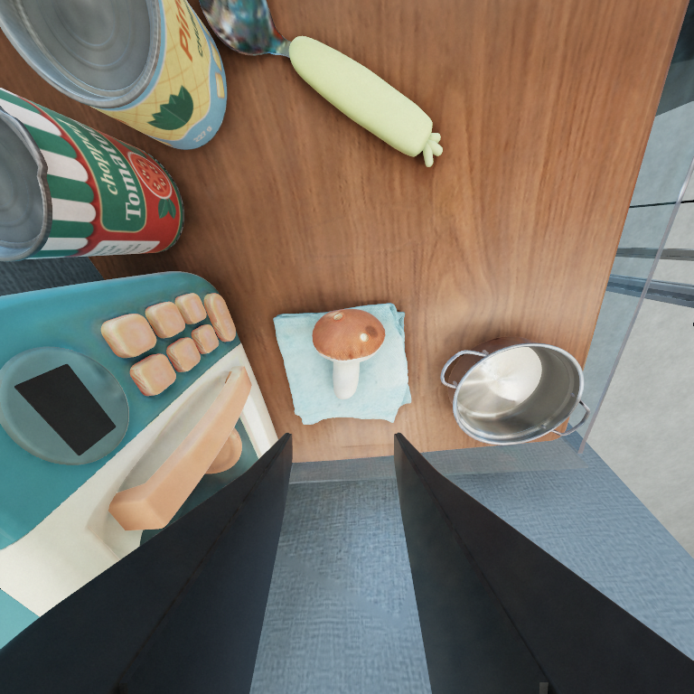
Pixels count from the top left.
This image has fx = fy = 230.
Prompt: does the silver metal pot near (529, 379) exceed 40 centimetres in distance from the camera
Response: No.

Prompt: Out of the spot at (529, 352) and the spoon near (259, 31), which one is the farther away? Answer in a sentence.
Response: Comparing how far the spot at (529, 352) and the spoon near (259, 31) are from the camera, the farther is the spot at (529, 352).

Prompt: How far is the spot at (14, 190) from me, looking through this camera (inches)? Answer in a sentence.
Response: The spot at (14, 190) appears at a camera distance of 3.9 inches.

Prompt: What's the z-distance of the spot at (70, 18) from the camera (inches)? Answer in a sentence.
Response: The estimated depth of the spot at (70, 18) from the camera is 3.8 inches.

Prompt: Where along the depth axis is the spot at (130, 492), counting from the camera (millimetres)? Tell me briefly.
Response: The depth of the spot at (130, 492) is 100 millimetres.

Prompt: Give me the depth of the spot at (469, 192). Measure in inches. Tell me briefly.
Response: The spot at (469, 192) is at a depth of 6.2 inches.

